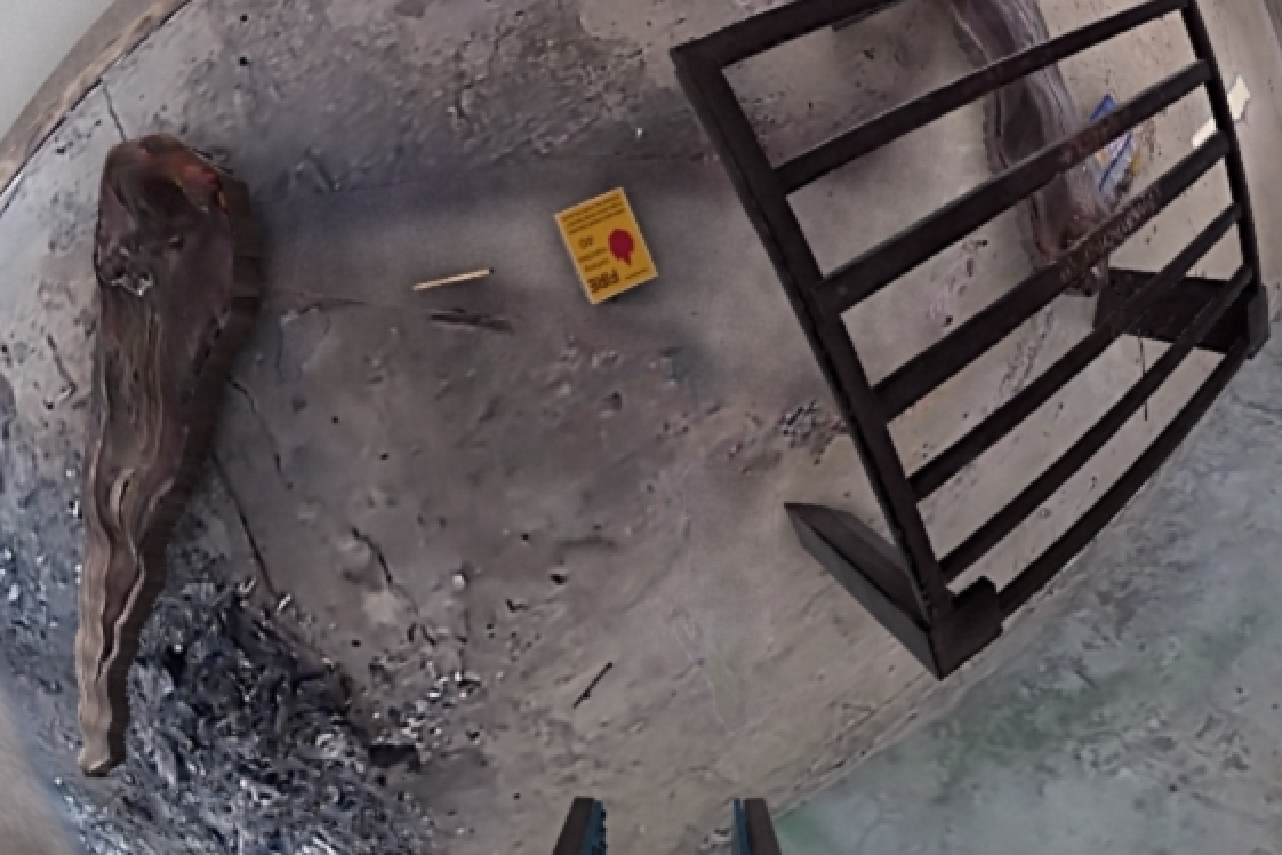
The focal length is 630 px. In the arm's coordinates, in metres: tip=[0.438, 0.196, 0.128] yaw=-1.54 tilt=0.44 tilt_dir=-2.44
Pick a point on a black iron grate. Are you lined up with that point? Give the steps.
Black iron grate: at (896, 584)
Spot straight below the gripper: (570, 531)
Offset right in the picture ~ 0.144 m
Offset up in the picture ~ -0.002 m
Picture right, in the arm's axes = (cos(yaw), sin(yaw)) = (cos(-1.54), sin(-1.54)) = (0.031, -1.000)
Picture up, in the arm's axes = (-sin(yaw), cos(yaw)) = (1.000, 0.031)
Move = offset right * picture right + offset up * picture up = 0.144 * (0.031, -1.000) + (-0.002) * (1.000, 0.031) = (0.002, -0.144) m
New position = tip + move = (0.438, 0.196) + (0.002, -0.144) = (0.440, 0.052) m
Distance to move = sqrt(0.002**2 + (-0.144)**2) = 0.144 m
Lined up (within 0.02 m)? 0.144 >= 0.02, so no
